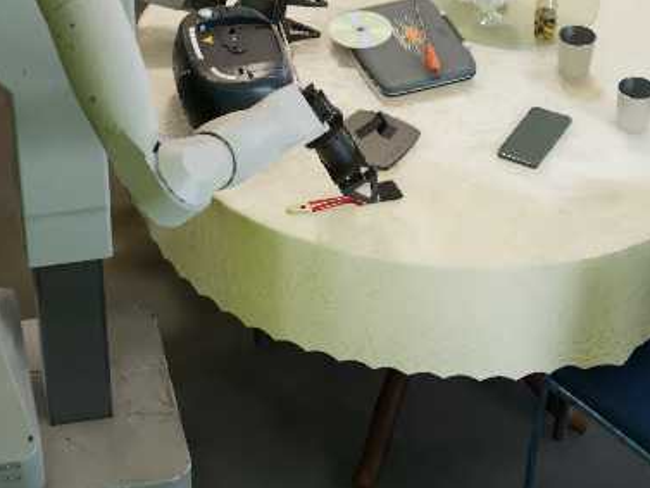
The silver metal cup seen at (x=569, y=45) from the spot at pixel (x=328, y=150), distance?
1) 0.61 meters 2) 0.98 meters 3) 1.58 meters 4) 0.38 meters
1
farther from camera: the spot at pixel (x=307, y=216) or the spot at pixel (x=392, y=450)?
1) the spot at pixel (x=307, y=216) 2) the spot at pixel (x=392, y=450)
2
The black phone seen at (x=543, y=138) to the cd disc seen at (x=373, y=23), how far?
1) 0.44 meters 2) 0.27 meters
1
